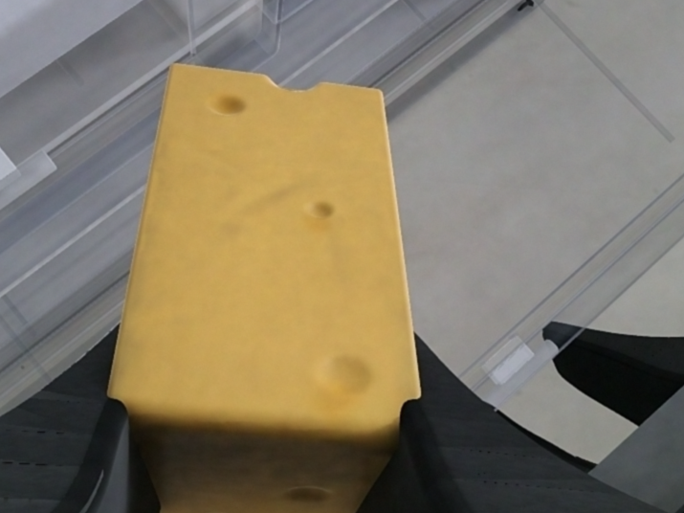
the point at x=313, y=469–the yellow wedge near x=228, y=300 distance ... 2.2 cm
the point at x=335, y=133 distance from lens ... 12.9 cm
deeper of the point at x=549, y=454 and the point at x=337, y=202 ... The point at x=337, y=202
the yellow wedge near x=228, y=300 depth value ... 10.0 cm
